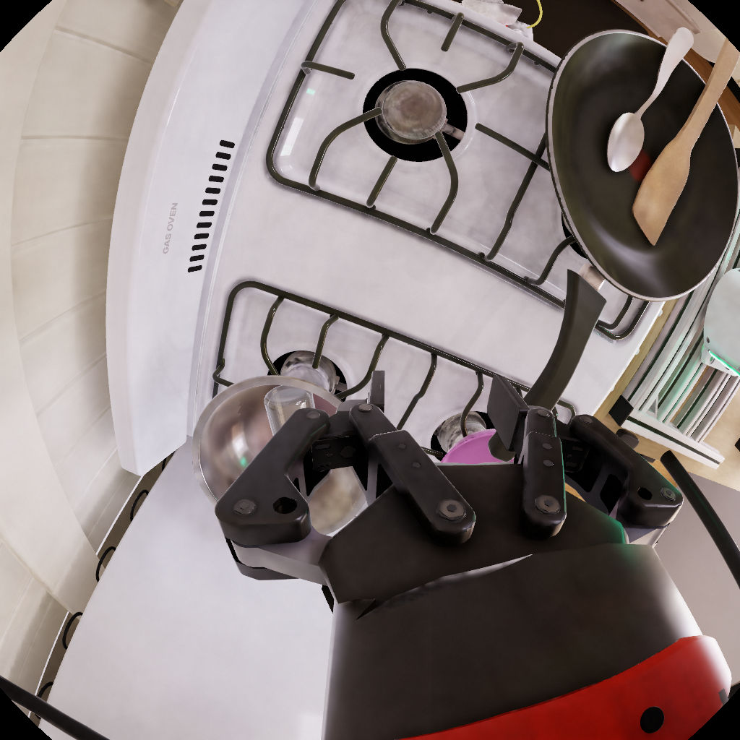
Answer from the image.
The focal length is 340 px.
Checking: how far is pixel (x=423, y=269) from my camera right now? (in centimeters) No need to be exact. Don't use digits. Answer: Thirty-one centimetres.
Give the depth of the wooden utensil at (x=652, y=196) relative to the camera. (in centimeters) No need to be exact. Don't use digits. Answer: Twenty-two centimetres.
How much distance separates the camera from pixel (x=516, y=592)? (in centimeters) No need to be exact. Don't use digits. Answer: Three centimetres.
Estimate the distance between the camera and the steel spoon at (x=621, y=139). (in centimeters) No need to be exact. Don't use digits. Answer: Twenty centimetres.
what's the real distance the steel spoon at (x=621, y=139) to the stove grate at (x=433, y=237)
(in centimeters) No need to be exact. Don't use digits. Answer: Twenty-two centimetres.
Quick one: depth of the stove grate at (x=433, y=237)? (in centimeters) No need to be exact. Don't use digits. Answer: Thirty centimetres.
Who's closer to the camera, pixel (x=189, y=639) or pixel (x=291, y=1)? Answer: Pixel (x=291, y=1).
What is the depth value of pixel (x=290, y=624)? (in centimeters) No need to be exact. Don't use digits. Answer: Thirty-three centimetres.
